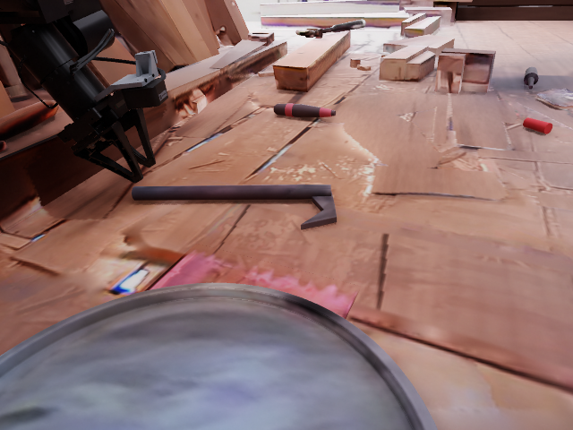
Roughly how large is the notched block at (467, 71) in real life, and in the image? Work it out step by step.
Physical size ≈ 12.4 cm
Edge pixels: (437, 70), (492, 73)
Size in pixels = √((492 - 437)² + (73 - 70)²) = 55 px
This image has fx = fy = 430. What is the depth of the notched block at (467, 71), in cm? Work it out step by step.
Depth = focal length × physical size / size in pixels = 430 × 12.4 / 55 = 96.9 cm
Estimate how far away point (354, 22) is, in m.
1.653
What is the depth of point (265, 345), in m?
0.345
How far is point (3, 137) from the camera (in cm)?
56.8
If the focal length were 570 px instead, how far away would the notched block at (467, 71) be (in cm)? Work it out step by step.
Depth = focal length × physical size / size in pixels = 570 × 12.4 / 55 = 128.5 cm
